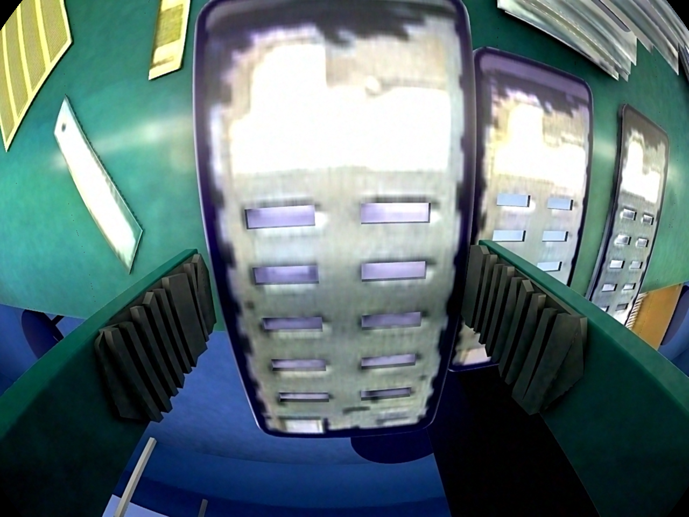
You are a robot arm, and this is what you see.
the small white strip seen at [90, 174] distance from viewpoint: 0.099 m
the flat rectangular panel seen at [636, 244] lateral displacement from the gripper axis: right by 0.201 m
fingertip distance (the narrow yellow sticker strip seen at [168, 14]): 0.139 m
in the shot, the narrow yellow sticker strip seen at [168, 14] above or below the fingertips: above
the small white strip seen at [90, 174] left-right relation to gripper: left
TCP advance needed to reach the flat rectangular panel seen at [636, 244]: 0.039 m
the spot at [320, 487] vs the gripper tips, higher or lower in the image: lower
